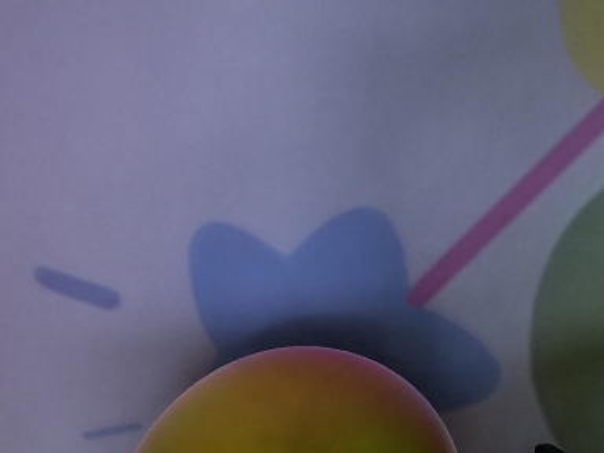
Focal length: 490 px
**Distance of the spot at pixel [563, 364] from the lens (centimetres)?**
11.7 cm

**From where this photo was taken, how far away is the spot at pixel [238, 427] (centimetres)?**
8.0 cm

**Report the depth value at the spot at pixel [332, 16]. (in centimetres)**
10.1 cm

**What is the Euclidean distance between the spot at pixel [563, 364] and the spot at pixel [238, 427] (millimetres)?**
83 mm

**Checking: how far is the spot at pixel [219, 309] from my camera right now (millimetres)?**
122 mm

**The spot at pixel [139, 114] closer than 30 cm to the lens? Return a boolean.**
true

